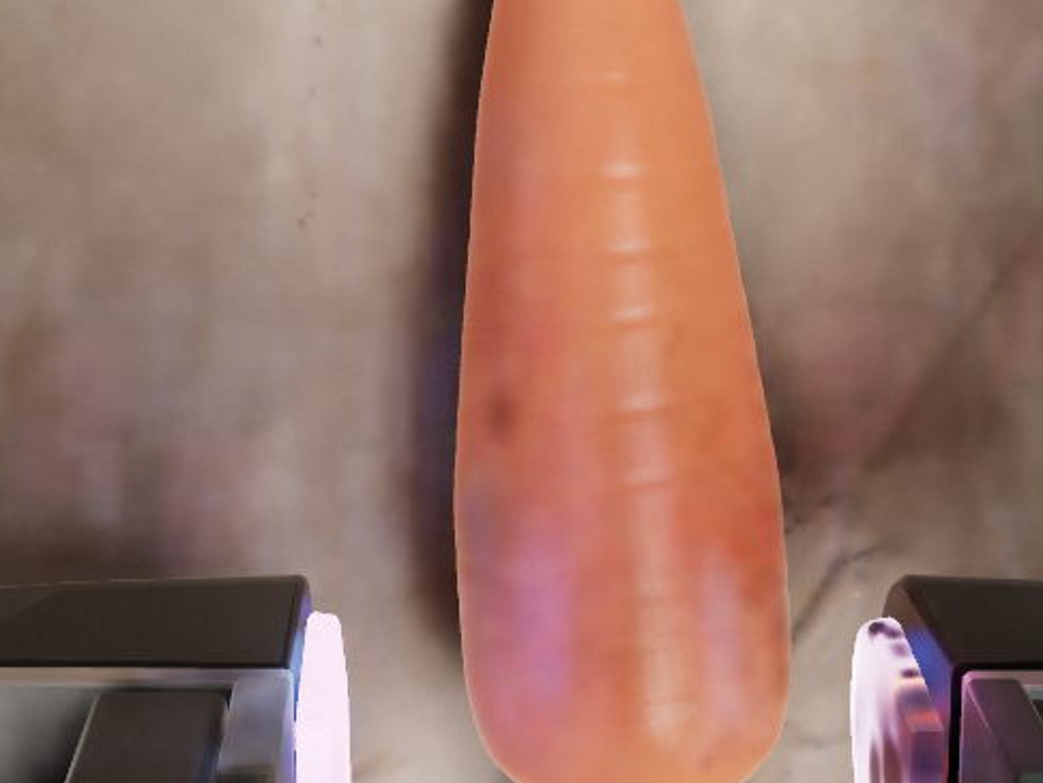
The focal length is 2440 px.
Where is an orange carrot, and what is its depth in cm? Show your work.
Location: (619, 312)
Edges: (465, 302), (742, 286)
Size in the image = sqrt((742 - 465)^2 + (302 - 286)^2) = 277 px
Actual size ≈ 2.4 cm
Distance from the camera = focal length * actual size / size in the image = 2440 * 2.4 / 277 = 21.1 cm
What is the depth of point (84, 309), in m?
0.220
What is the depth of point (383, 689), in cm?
23.3
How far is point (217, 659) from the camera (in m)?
0.177
